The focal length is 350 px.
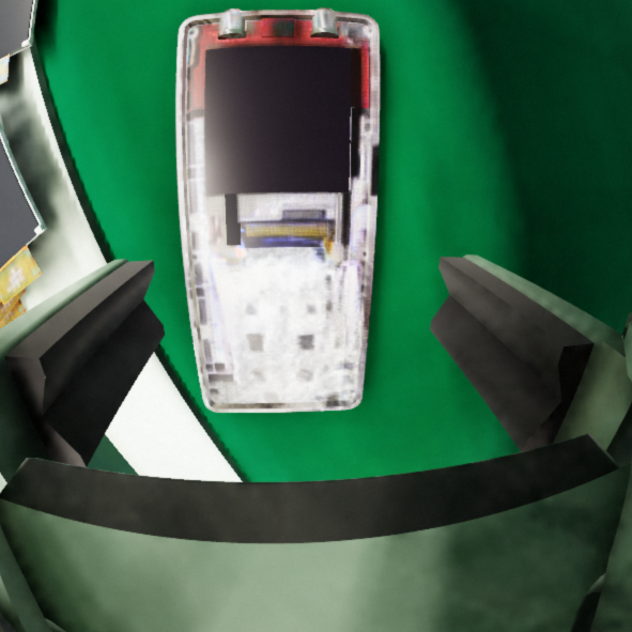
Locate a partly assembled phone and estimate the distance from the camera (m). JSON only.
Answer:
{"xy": [280, 222], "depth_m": 0.099}

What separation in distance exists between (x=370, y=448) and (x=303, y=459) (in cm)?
3.1

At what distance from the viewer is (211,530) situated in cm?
1.9

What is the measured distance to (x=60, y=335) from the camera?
4.3 centimetres

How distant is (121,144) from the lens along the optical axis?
91 millimetres

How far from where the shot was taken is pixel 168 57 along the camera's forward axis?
0.082m

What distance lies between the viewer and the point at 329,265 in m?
0.106

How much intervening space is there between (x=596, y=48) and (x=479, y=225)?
4.19 inches

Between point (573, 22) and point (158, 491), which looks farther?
point (573, 22)

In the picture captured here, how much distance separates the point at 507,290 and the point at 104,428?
0.270ft

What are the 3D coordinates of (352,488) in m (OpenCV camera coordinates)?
(0.003, 0.012, 0.022)

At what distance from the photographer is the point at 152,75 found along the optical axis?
0.083m

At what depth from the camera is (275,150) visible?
3.55 inches

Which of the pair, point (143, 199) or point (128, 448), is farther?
point (128, 448)

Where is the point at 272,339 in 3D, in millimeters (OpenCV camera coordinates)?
(-14, 8, 114)

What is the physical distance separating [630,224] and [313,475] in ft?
0.646

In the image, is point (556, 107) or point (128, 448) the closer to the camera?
point (556, 107)

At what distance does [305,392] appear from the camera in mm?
124
